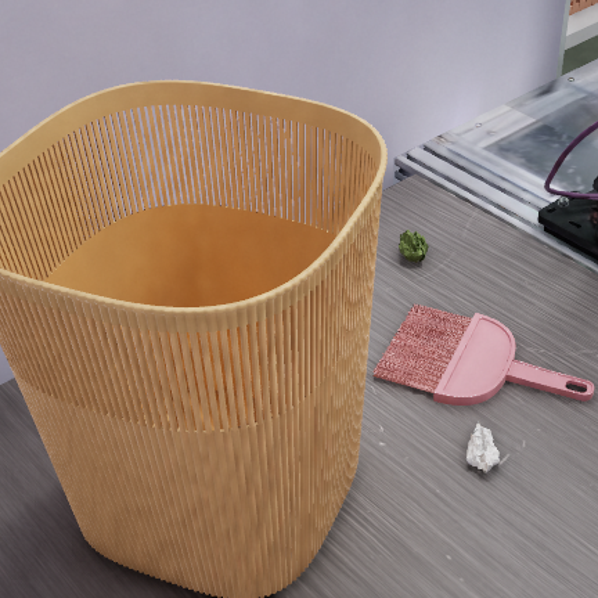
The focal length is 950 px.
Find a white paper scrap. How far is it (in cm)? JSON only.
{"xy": [483, 450], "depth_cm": 80.1}
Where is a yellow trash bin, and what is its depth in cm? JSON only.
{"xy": [114, 417], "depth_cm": 57.9}
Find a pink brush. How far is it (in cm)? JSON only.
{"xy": [425, 355], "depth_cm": 90.1}
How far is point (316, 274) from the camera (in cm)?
53.5
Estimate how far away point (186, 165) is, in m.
0.739
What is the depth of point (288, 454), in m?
0.612
